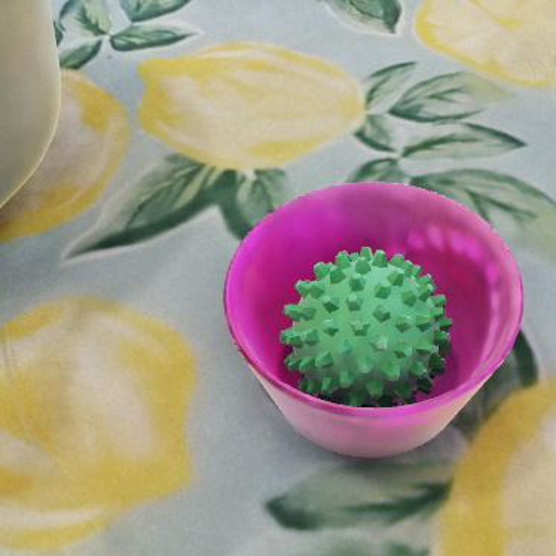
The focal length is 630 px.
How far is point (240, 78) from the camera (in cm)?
22.3
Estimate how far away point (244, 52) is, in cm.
23.2
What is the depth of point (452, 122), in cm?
20.3
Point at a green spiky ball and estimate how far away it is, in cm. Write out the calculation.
Pixel: (348, 360)
Edge pixels: (293, 323), (448, 333)
Apparent size = √((448 - 293)² + (333 - 323)²) = 155 px
True size ≈ 3.2 cm
Depth = focal length × true size / apparent size = 630 × 3.2 / 155 = 13.0 cm
